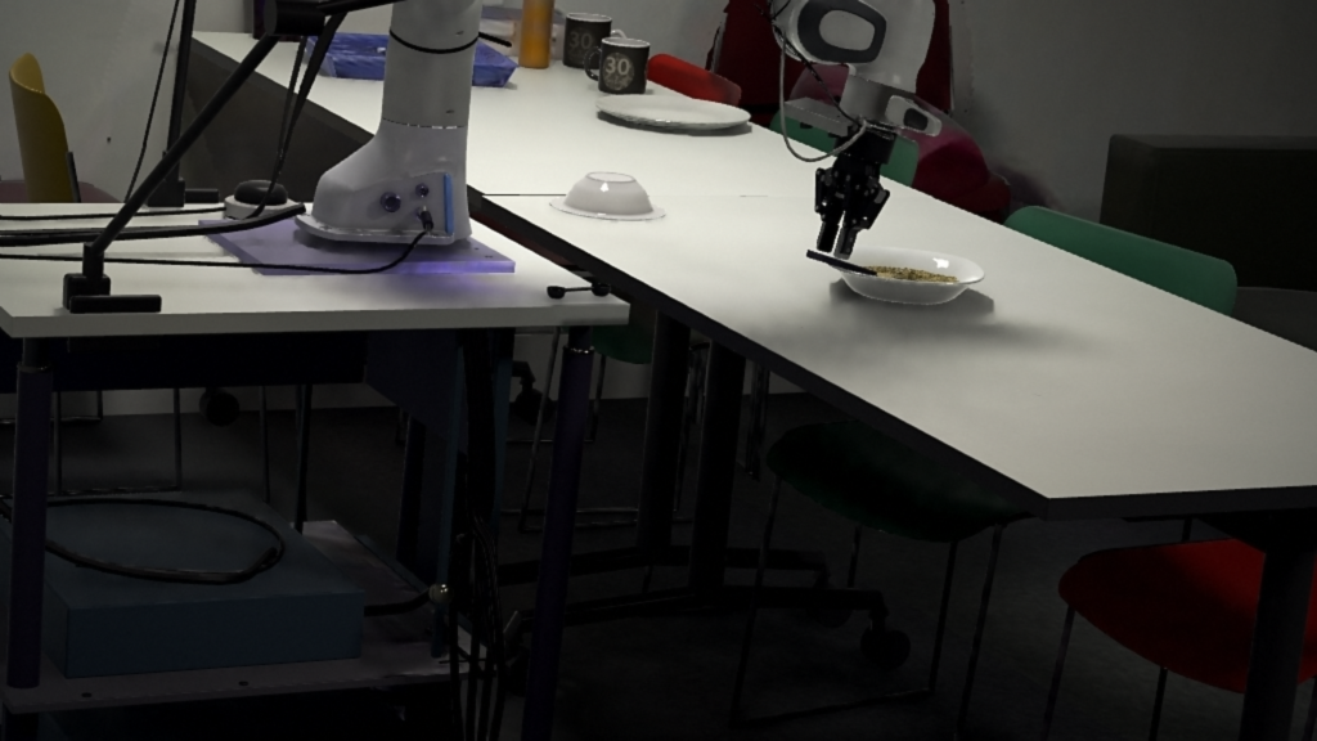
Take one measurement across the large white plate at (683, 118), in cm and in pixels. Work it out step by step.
Physical size ≈ 25.6 cm
Edges: (595, 105), (748, 119)
Size in pixels = √((748 − 595)² + (119 − 105)²) = 154 px
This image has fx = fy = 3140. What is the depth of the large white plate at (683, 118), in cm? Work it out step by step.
Distance = focal length × physical size ÷ size in pixels = 3140 × 25.6 ÷ 154 = 522.0 cm
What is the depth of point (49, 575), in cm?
375.2
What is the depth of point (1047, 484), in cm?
324.4
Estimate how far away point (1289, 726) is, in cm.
349.2
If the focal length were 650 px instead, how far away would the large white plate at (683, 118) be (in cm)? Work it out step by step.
Distance = focal length × physical size ÷ size in pixels = 650 × 25.6 ÷ 154 = 108.1 cm
